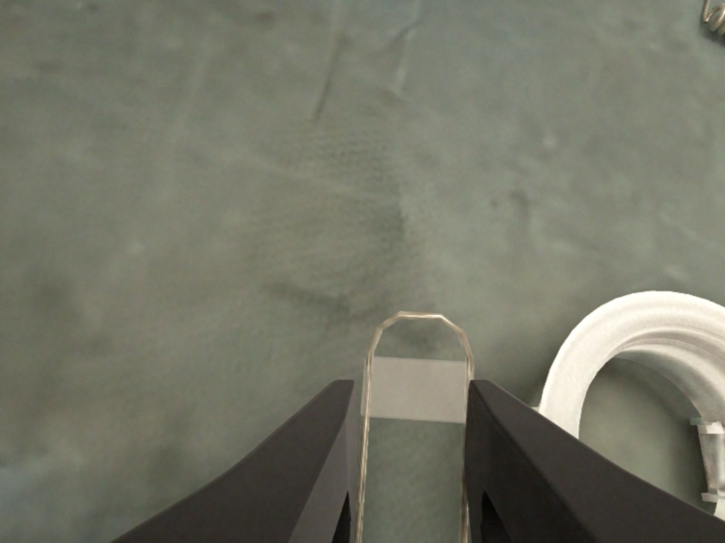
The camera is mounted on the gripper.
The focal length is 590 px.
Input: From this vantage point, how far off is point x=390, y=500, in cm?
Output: 11.7 cm.
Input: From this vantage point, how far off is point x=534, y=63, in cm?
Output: 15.8 cm.
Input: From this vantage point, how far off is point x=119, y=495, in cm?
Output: 11.1 cm.
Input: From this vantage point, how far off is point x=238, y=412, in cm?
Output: 11.8 cm.
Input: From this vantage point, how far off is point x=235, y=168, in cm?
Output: 13.5 cm.
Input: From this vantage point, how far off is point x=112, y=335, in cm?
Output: 11.9 cm.
